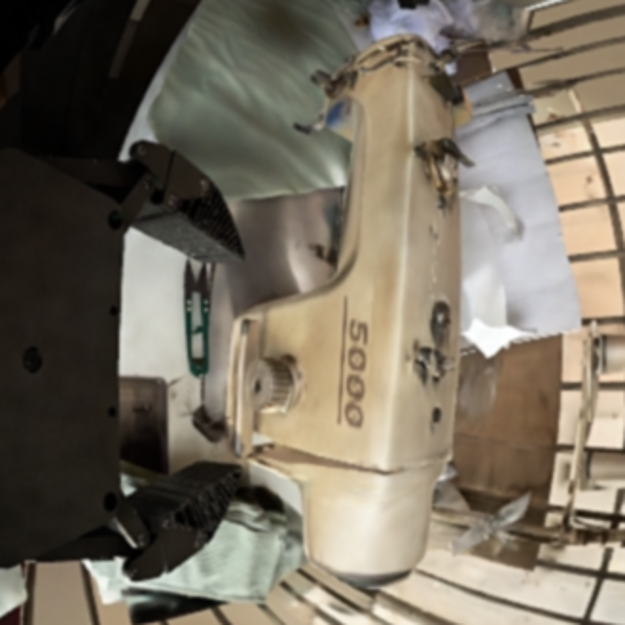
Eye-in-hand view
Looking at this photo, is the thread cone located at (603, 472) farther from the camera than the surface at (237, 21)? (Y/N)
N

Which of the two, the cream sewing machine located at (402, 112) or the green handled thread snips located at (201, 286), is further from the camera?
the green handled thread snips

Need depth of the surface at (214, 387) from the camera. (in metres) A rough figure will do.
0.36 metres

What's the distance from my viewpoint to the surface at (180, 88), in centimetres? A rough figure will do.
36 centimetres

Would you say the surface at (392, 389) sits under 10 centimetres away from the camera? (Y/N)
N

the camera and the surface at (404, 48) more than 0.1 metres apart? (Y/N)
Y

